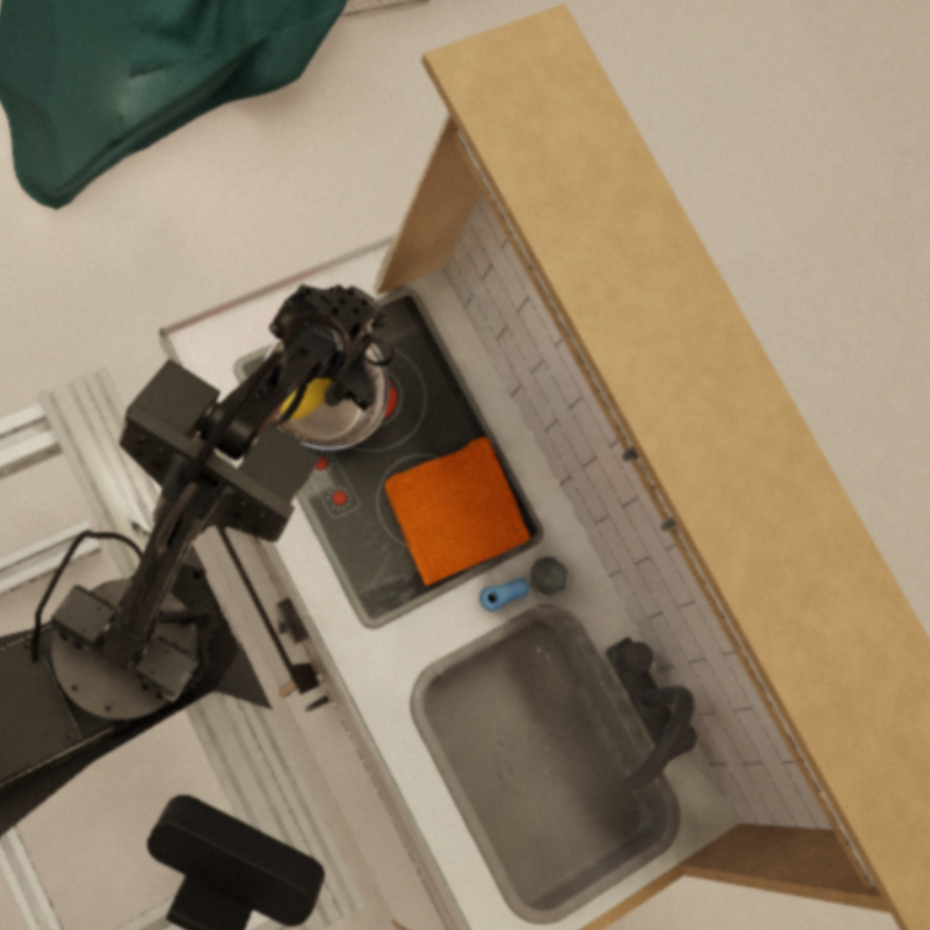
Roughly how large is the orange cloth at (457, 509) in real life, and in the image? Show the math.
Actual size ~ 11.0 cm
Edges: (402, 534), (509, 487)
Apparent size = sqrt((509 - 402)**2 + (534 - 487)**2) = 117 px
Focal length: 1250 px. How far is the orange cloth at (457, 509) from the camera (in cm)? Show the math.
Depth = focal length * actual size / apparent size = 1250 * 11.0 / 117 = 117.5 cm
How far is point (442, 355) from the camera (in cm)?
119.2
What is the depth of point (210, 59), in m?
1.67
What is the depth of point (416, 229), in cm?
107.4
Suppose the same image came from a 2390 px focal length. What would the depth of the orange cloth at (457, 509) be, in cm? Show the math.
Depth = focal length * actual size / apparent size = 2390 * 11.0 / 117 = 224.7 cm
